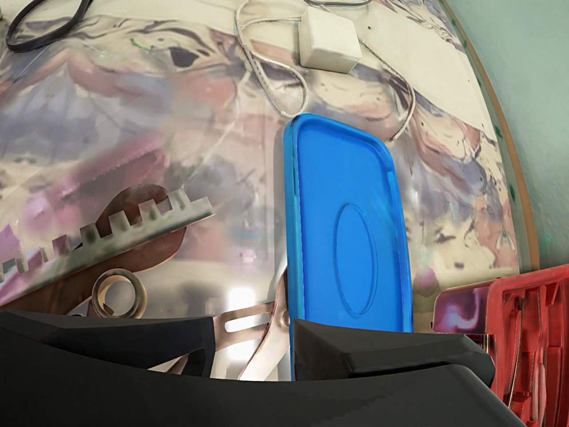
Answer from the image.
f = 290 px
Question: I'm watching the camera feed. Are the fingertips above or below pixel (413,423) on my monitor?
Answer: above

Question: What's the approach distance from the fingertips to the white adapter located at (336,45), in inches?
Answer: 5.4 inches

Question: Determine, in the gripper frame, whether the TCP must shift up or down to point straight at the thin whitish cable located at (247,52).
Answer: up

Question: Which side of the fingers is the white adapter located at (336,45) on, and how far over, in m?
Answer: right: 0.057 meters

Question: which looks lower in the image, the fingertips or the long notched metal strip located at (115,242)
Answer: the fingertips

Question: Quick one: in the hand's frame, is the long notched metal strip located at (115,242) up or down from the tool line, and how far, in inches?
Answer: up: 1.0 inches

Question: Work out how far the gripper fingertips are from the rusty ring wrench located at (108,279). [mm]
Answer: 82 millimeters

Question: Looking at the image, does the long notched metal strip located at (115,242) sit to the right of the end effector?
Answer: no

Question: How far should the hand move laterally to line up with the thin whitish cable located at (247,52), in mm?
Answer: left: 19 millimeters

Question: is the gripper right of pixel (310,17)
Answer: no

